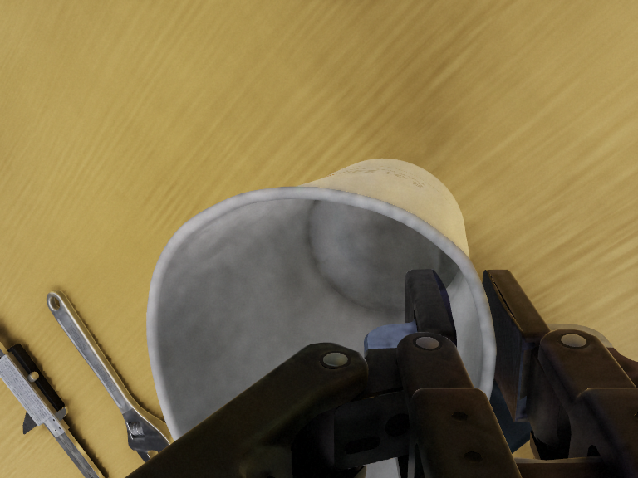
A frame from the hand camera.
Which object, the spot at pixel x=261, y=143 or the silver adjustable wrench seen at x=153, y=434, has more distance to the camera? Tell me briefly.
It's the silver adjustable wrench seen at x=153, y=434.
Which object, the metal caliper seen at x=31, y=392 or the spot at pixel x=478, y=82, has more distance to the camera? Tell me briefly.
It's the metal caliper seen at x=31, y=392.
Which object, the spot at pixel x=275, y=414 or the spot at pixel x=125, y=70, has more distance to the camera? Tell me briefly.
It's the spot at pixel x=125, y=70.
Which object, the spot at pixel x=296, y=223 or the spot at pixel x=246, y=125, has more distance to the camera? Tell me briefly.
It's the spot at pixel x=246, y=125.
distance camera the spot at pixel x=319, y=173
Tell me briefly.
Roughly 321mm.
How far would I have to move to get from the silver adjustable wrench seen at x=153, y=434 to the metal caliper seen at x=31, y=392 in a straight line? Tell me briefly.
Somewhere around 115mm.
